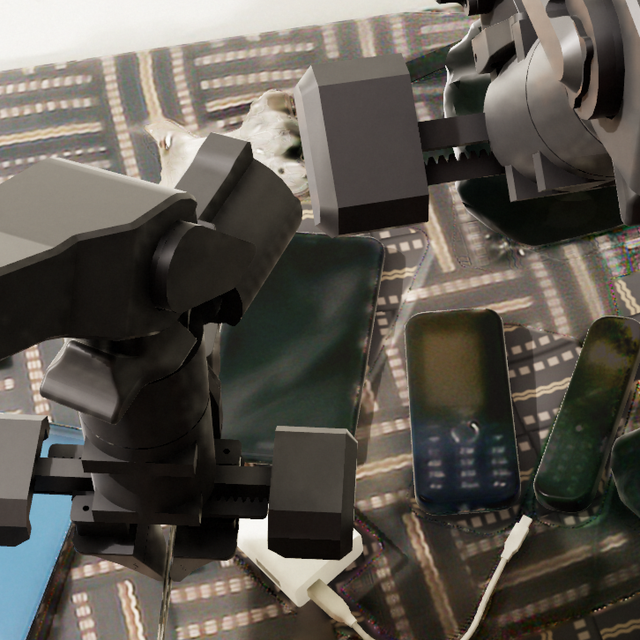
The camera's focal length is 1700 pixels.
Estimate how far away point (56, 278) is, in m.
0.600
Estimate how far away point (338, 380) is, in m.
0.964
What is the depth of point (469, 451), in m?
0.926
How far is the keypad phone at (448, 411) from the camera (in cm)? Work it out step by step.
Real span ≈ 5.7 cm
Edge pixels: (410, 415), (512, 407)
Apparent span = √((512 − 410)² + (415 − 407)²) = 102 px
Distance from the camera = focal length × real span ÷ apparent span = 1700 × 5.7 ÷ 102 = 95.0 cm
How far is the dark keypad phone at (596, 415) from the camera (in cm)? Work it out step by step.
Real span ≈ 3.4 cm
Edge pixels: (561, 404), (619, 423)
Apparent span = √((619 − 561)² + (423 − 404)²) = 61 px
Distance from the camera = focal length × real span ÷ apparent span = 1700 × 3.4 ÷ 61 = 94.8 cm
